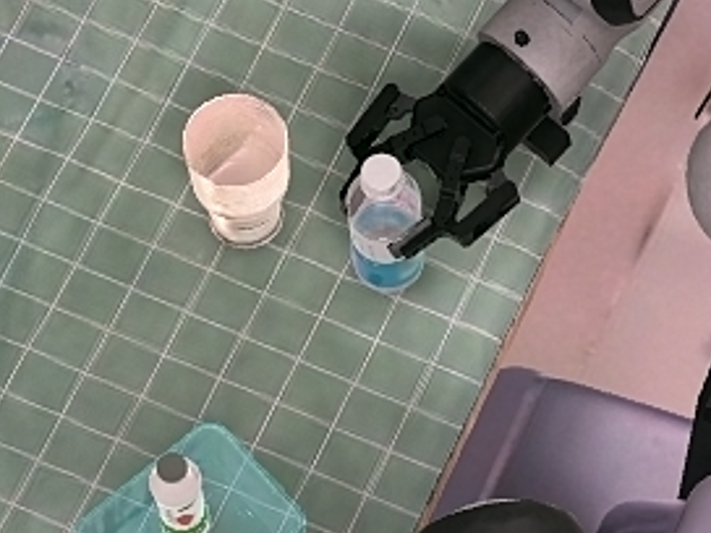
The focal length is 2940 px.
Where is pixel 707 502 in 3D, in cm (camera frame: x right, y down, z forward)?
(26.2, 17.6, 218.3)

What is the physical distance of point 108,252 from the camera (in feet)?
7.589

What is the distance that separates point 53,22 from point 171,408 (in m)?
0.355

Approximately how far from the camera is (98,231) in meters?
2.321

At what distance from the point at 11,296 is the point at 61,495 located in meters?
0.171

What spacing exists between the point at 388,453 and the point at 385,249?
0.156 meters

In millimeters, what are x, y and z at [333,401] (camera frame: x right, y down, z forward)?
(-17, 103, 2255)

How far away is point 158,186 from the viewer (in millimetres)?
2336

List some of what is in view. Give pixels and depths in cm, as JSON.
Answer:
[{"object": "clear plastic bottle", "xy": [372, 270], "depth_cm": 225.1}, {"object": "small white bottle", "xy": [189, 510], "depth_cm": 209.1}, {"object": "white cup", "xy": [241, 152], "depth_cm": 228.8}]

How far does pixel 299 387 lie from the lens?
226.0 cm

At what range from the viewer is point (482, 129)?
2219mm

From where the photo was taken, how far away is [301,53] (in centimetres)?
238.2

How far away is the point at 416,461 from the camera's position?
2.232 m

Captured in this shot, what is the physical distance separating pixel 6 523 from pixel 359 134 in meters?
0.396

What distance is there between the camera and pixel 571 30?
2203 mm
